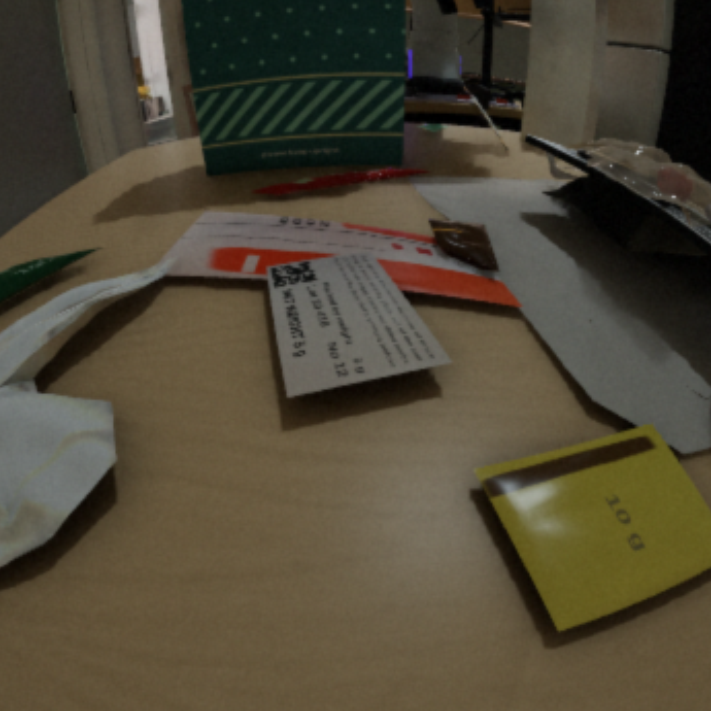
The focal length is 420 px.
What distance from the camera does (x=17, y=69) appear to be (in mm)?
1026

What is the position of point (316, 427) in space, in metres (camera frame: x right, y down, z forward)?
(-0.013, 0.024, 0.138)

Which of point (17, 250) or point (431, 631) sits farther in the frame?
point (17, 250)

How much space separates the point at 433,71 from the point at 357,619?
3.556 ft

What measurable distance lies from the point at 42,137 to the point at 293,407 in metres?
2.006

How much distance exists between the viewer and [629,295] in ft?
0.668

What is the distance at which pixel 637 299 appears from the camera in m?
0.201

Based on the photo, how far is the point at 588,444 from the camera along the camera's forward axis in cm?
12.0

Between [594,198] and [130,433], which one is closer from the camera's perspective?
[130,433]

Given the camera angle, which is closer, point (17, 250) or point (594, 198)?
point (594, 198)

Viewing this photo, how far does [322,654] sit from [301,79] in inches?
16.99

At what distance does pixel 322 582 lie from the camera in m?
0.096

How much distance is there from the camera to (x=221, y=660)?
78mm

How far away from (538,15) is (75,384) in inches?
28.05

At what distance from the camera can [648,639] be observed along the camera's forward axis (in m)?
0.075

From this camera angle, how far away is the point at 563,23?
0.419 m

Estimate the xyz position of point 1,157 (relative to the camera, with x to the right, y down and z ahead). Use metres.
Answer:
(-1.431, -0.856, 1.140)

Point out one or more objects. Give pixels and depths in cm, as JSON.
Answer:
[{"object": "white paper towel roll", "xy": [573, 66], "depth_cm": 45.4}, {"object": "small white packet", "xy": [367, 326], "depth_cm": 16.1}, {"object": "green paper bag", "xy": [336, 29], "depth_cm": 30.9}, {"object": "yellow packet", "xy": [648, 536], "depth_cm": 9.0}]
